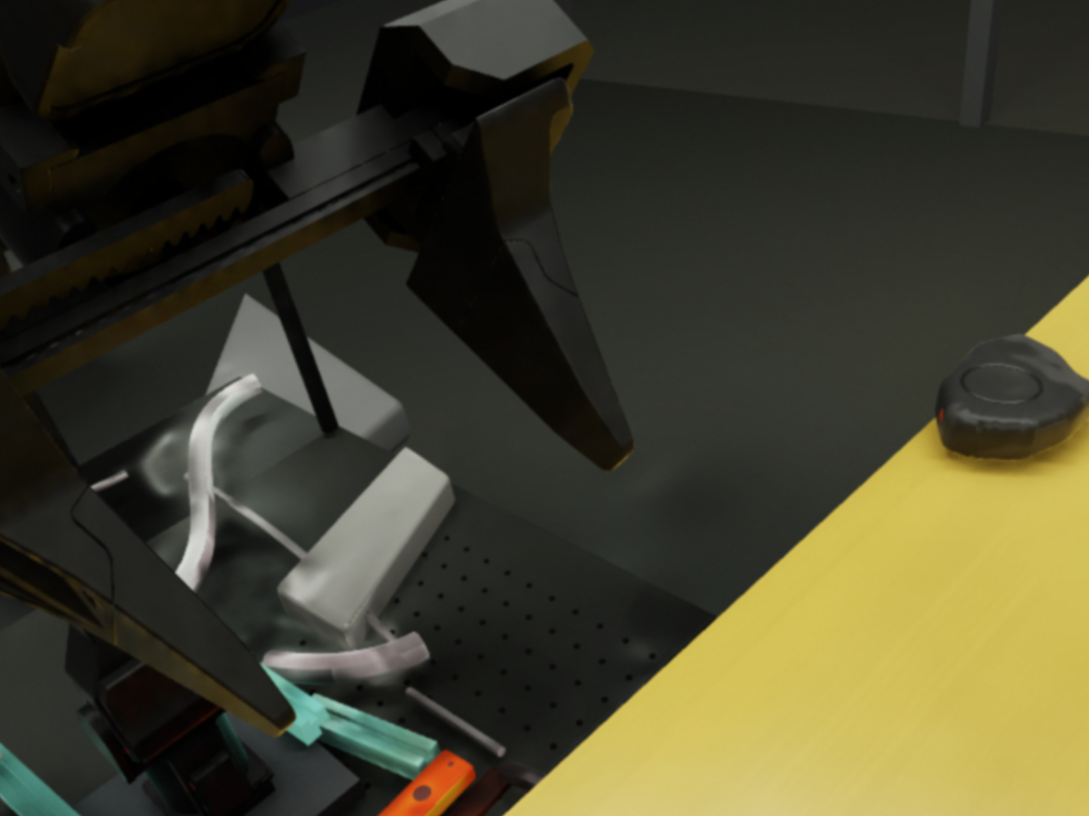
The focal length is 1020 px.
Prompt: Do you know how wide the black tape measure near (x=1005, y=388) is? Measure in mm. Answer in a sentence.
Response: I'd put it at 82 millimetres.

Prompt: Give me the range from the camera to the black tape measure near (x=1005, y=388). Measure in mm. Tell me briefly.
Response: Roughly 616 millimetres.

